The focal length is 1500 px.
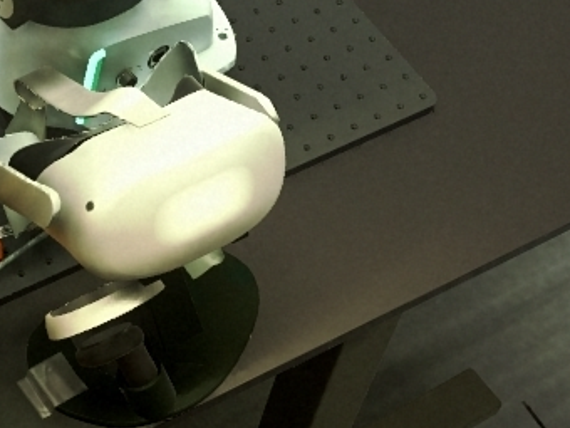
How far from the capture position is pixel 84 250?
0.986 m

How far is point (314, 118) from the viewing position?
1.329 m

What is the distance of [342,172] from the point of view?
4.295ft

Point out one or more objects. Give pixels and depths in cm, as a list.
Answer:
- white vr headset [217,136]: 100.5 cm

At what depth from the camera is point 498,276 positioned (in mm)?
2348

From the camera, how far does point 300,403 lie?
1.649m

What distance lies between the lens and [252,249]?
1.243m

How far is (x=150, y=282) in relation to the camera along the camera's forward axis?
3.364ft

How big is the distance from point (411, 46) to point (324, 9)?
87mm

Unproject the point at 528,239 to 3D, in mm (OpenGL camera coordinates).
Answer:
(203, -22, -1300)

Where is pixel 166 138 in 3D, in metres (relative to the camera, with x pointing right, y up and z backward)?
(-0.079, 0.050, -1.005)

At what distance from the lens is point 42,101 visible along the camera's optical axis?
113.9cm
